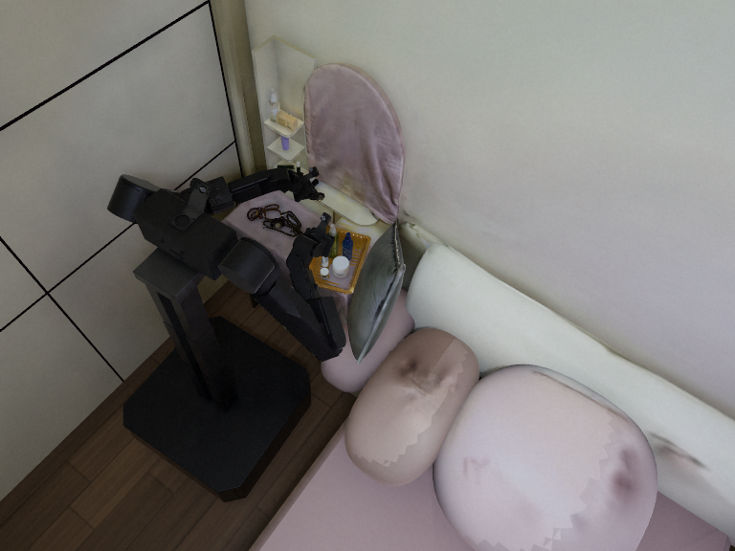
Between the pink cloth at column 358, row 107 and the surface at column 323, row 178, which is at greater depth?
=> the surface at column 323, row 178
Between the surface at column 600, row 141 and the grey cushion at column 389, row 268, which is at greater depth?
=> the grey cushion at column 389, row 268
Between the surface at column 732, row 377 and the surface at column 138, row 453, which is at greater depth?
=> the surface at column 138, row 453
Judging from the image, how far is the grey cushion at column 389, row 268 from the surface at column 323, row 178? In meters, please.
=> about 0.57 metres
From this vantage point, how far off is the surface at column 606, row 374? In meters, please.
=> about 1.86 metres
What is the depth value of the surface at column 279, row 58? In meters, please.
=> about 1.87 metres
Guess how far the surface at column 637, row 469 is from the lens. In meters, please.
=> about 1.72 metres
Please give distance of the pink cloth at column 358, row 107 from the surface at column 600, row 141. In meters, please.
=> about 0.76 metres
